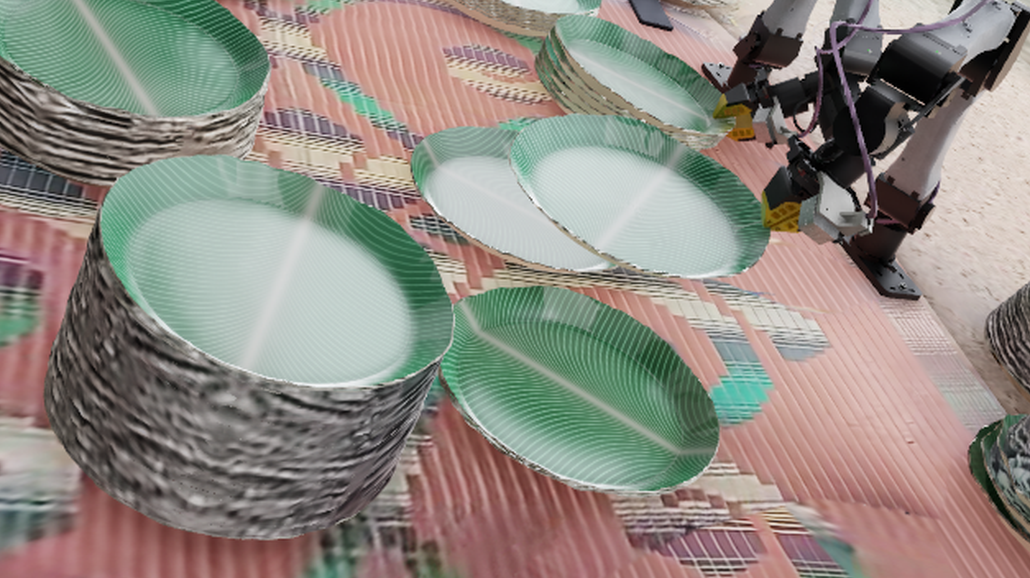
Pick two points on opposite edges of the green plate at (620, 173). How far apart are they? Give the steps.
True span ≈ 32.1 cm
Edge pixels: (519, 131), (756, 264)
Apparent span = sqrt((756 - 519)^2 + (264 - 131)^2) = 272 px
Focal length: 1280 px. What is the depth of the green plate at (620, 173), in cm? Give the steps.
Depth = focal length * true span / apparent span = 1280 * 32.1 / 272 = 151.1 cm
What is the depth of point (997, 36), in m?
1.536
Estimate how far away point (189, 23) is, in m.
1.596
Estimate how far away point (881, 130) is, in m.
1.350
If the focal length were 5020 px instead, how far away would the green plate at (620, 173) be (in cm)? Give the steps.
Depth = focal length * true span / apparent span = 5020 * 32.1 / 272 = 592.4 cm
